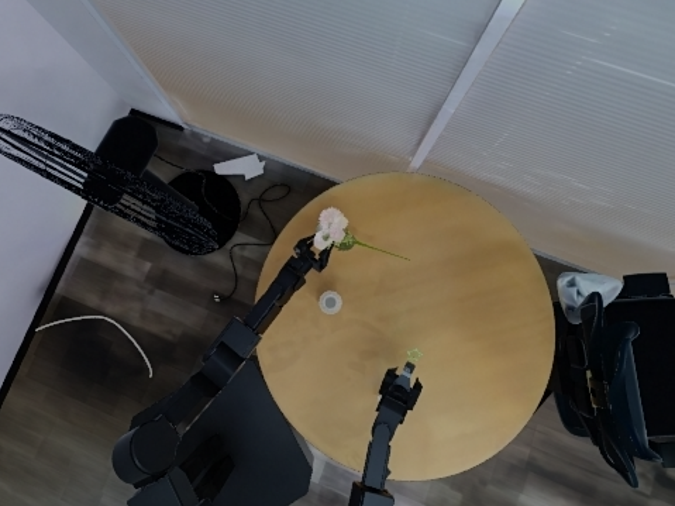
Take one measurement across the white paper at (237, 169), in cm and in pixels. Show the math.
Actual size ≈ 22.8 cm
Edges: (220, 174), (264, 163)
Size in the image = √((264 - 220)² + (174 - 163)²) = 45 px
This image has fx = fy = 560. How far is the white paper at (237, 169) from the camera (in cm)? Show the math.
Distance = focal length × actual size / size in the image = 560 × 22.8 / 45 = 283.7 cm
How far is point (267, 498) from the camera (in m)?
2.225
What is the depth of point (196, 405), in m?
1.494
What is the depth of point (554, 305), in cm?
210.7
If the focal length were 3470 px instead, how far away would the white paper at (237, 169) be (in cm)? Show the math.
Distance = focal length × actual size / size in the image = 3470 × 22.8 / 45 = 1758.1 cm
